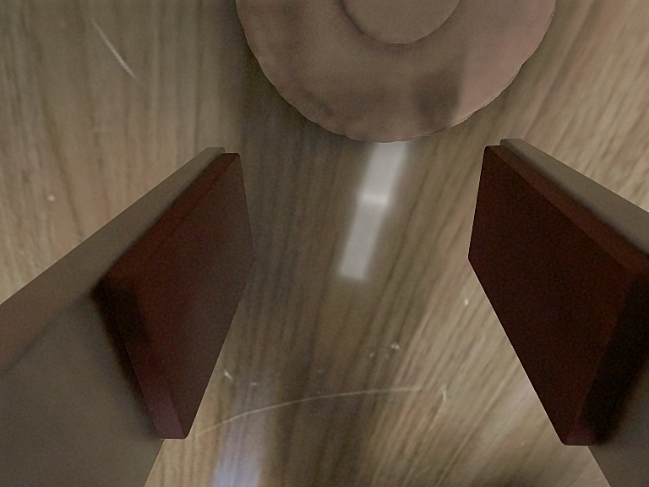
### Identify the one closer to the camera: the point at (460, 18) or the point at (470, 401). Return JSON.
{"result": "point at (460, 18)"}

### Identify the one closer to the camera: the point at (548, 107) or the point at (344, 288). Return JSON.
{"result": "point at (548, 107)"}

### Identify the one closer to the camera: the point at (340, 468) or the point at (471, 123). Return JSON.
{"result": "point at (471, 123)"}

### Distance of the point at (205, 107) from the lens? (Unit: inches) Return JSON.
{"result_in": 5}

